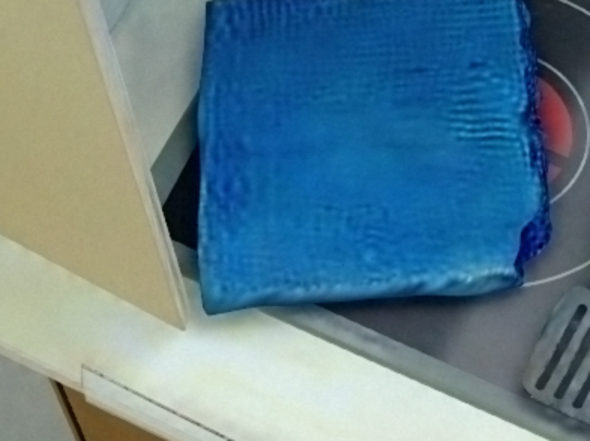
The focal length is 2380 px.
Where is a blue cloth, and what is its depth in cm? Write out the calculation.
Pixel: (445, 171)
Edge pixels: (199, 157), (543, 131)
Size in pixels = √((543 - 199)² + (157 - 131)²) = 345 px
True size ≈ 10.7 cm
Depth = focal length · true size / size in pixels = 2380 · 10.7 / 345 = 73.8 cm
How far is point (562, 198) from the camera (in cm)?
73.9
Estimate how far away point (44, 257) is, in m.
0.74
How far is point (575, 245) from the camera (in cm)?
73.2
